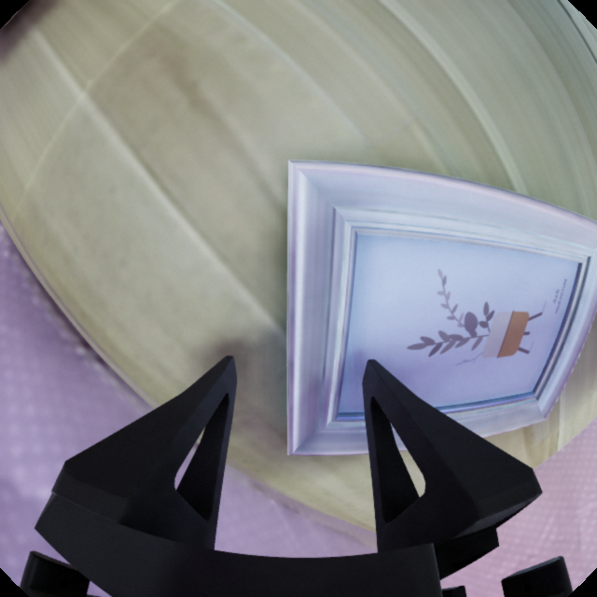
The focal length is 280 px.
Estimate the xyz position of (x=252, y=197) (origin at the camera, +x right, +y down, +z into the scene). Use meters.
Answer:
(-0.019, -0.042, 0.109)

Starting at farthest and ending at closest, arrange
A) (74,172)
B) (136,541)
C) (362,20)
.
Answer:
(74,172) > (362,20) > (136,541)

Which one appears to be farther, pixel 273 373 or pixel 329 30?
pixel 273 373

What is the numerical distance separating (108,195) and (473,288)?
0.179 metres

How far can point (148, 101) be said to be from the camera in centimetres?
9.0

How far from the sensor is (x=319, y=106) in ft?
0.307

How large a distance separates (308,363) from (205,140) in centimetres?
10.6

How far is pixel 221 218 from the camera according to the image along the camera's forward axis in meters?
0.112

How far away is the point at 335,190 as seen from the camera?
93 mm

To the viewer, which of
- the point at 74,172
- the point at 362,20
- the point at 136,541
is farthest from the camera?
the point at 74,172

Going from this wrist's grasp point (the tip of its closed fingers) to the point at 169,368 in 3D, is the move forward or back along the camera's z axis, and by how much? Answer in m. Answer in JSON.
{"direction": "forward", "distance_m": 0.034}

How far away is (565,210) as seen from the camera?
8.3 cm

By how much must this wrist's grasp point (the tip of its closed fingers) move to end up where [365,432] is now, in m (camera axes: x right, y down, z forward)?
(0.036, 0.045, 0.030)

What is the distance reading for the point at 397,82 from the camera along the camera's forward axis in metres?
0.087

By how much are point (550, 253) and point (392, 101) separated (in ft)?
0.350

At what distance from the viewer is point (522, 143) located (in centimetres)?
9.1

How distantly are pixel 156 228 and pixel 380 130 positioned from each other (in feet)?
0.352

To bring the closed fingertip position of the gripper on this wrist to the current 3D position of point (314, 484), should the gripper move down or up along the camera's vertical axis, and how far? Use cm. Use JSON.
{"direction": "down", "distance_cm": 11.8}

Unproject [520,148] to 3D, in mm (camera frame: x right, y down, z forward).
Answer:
(111, -75, 92)

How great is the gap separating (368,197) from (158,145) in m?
0.093

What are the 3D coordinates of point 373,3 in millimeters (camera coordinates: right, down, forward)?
(34, -134, 70)

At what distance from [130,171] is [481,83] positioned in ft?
0.563

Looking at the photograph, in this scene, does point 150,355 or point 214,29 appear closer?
point 214,29

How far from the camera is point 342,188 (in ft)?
0.301

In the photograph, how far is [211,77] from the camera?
88 millimetres

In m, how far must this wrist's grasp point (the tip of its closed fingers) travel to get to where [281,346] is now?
0.028

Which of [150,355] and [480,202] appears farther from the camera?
[150,355]
